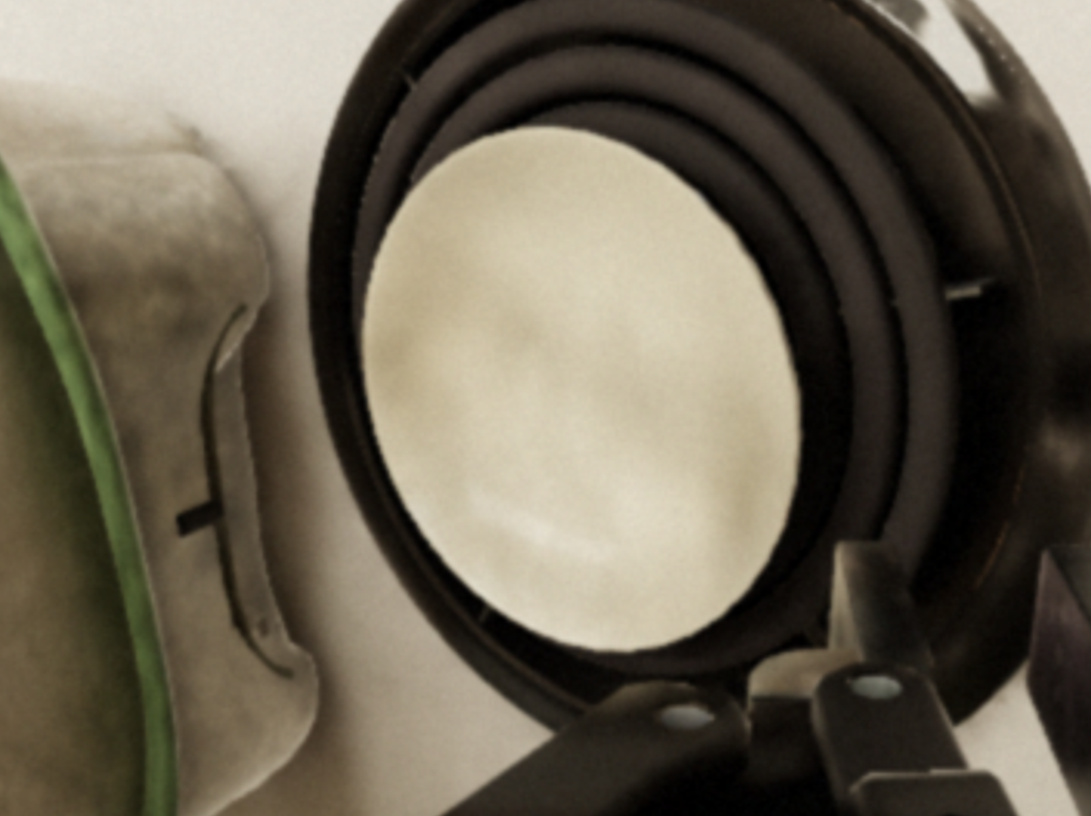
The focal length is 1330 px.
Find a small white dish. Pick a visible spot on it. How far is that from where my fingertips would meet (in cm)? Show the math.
Where the fingertips would meet: pixel (960, 609), depth ≈ 16.9 cm
Small white dish: pixel (622, 443), depth ≈ 26.0 cm
Forward = object depth - fingertip depth = 26.0 - 16.9 = 9.1 cm
Right of the fingertips ≈ -5.0 cm
Down from the fingertips ≈ -2.3 cm
Straight-line distance = sqrt(forward^2 + right^2 + down^2) = sqrt(9.1^2 + (-5.0)^2 + (-2.3)^2) = 10.6 cm
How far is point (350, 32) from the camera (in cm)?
28.5
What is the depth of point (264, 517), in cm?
34.5
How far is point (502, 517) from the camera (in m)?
0.274
